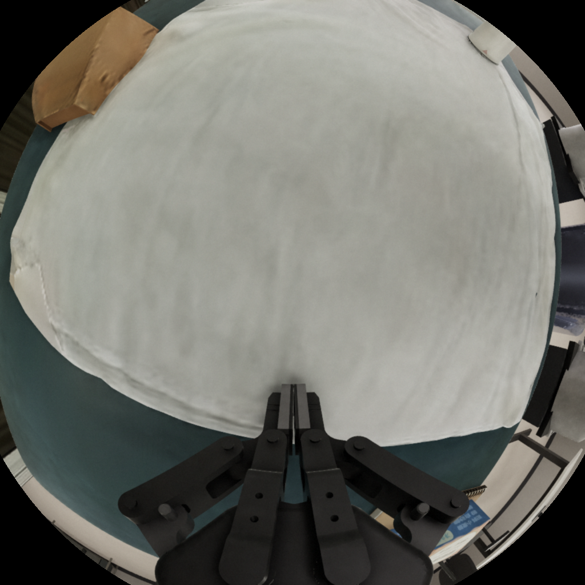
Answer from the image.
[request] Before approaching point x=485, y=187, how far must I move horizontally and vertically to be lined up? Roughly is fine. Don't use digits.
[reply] Seven inches to the right, then six inches up.
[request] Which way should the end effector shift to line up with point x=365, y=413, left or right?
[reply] Right.
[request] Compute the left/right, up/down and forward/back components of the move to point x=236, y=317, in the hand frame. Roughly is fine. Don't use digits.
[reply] One inch to the left, then two inches up, then one inch forward.
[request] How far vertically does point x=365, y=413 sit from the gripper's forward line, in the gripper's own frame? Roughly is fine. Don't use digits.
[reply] One inch down.
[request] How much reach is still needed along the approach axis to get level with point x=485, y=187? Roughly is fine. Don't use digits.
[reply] Two inches.
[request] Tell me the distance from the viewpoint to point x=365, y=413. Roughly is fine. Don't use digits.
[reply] Five inches.
